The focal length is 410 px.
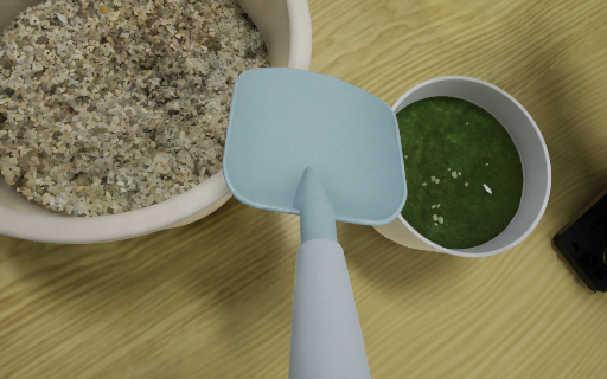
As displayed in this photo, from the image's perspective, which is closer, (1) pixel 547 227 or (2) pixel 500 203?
(2) pixel 500 203

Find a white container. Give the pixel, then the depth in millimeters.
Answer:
[465, 111], 325 millimeters

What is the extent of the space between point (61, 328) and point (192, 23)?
0.877 ft

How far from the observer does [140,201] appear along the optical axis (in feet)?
0.81

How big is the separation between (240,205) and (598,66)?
1.415ft

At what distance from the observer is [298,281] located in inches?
4.72

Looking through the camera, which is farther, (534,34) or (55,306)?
(534,34)

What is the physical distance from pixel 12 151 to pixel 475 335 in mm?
398

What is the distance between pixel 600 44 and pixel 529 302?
0.31 metres

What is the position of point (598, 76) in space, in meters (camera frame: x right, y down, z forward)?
(0.333, -0.128, 0.465)

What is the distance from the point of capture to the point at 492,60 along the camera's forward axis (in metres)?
0.45

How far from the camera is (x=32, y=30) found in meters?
0.27

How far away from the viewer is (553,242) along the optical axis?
1.371ft

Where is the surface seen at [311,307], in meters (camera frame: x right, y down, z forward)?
(0.002, 0.031, 0.110)

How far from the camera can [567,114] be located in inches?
17.71

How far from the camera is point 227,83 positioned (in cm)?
28.4

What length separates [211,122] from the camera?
263 millimetres

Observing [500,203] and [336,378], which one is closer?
[336,378]

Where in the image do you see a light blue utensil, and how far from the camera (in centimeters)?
(275,132), 17.6 centimeters
